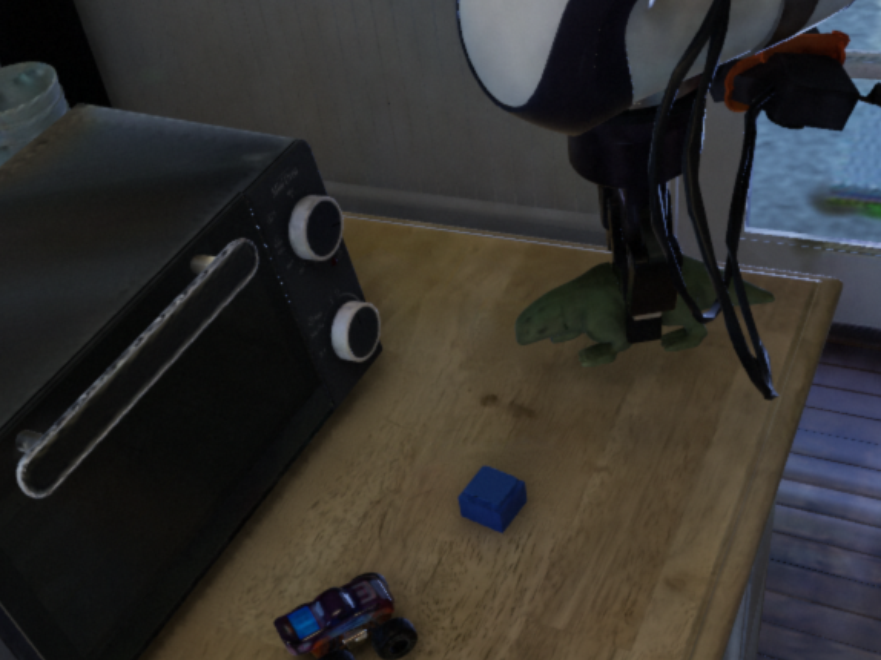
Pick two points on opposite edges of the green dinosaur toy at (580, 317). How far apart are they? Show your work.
True size ≈ 7.1 cm
Opposite edges: (514, 328), (624, 310)
Size in the image = sqrt((624 - 514)^2 + (328 - 310)^2) = 111 px
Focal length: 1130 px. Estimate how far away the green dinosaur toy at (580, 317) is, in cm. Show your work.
Distance from the camera = focal length * true size / size in the image = 1130 * 7.1 / 111 = 72.3 cm
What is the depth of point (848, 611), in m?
1.647
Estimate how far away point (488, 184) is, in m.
2.199
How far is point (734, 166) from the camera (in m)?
1.927
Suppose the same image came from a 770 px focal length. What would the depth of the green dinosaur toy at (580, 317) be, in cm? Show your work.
Distance from the camera = focal length * true size / size in the image = 770 * 7.1 / 111 = 49.3 cm
